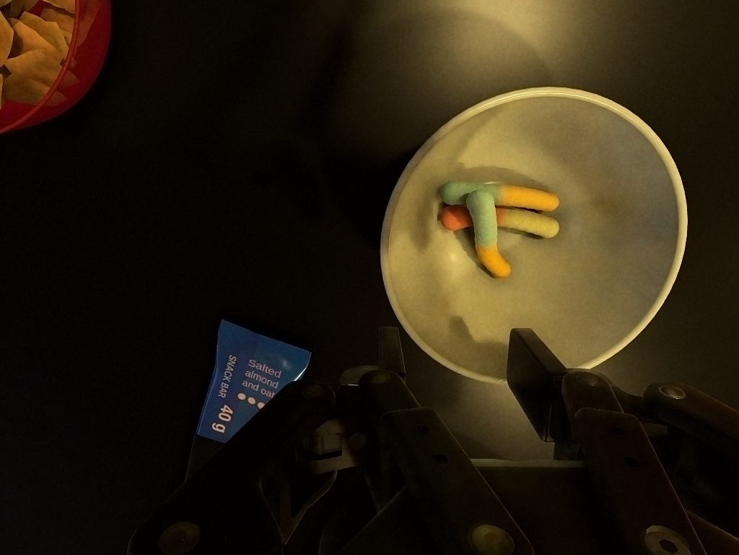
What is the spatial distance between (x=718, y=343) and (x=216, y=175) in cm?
28.7

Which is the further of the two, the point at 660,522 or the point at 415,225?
the point at 415,225

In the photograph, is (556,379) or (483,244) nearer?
(556,379)

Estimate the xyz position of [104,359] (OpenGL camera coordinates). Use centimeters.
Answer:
(-15.0, -4.6, -25.7)

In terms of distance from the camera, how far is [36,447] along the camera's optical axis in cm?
27.4

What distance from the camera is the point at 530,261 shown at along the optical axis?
9.04 inches

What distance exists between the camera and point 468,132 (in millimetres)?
183

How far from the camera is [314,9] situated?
0.20 metres

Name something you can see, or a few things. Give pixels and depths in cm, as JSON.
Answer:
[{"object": "gummy worm", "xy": [512, 194], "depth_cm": 20.2}]

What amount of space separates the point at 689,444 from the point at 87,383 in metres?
0.28

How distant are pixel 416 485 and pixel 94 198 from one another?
0.22 m

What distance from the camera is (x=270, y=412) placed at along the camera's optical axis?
0.345 feet

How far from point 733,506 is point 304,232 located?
191 millimetres

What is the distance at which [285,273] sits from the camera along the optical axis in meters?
0.24

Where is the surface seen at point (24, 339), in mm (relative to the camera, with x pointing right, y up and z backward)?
(-192, -34, -253)

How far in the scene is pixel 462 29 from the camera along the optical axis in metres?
0.21

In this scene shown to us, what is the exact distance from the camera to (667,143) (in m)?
0.22

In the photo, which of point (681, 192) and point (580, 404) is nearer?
point (580, 404)
